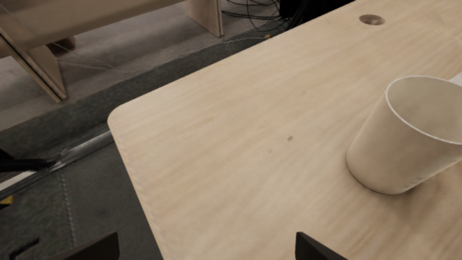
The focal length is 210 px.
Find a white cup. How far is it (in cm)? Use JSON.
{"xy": [412, 118], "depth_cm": 21.1}
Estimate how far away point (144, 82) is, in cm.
136.4
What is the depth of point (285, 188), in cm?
22.6
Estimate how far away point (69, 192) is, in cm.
91.0
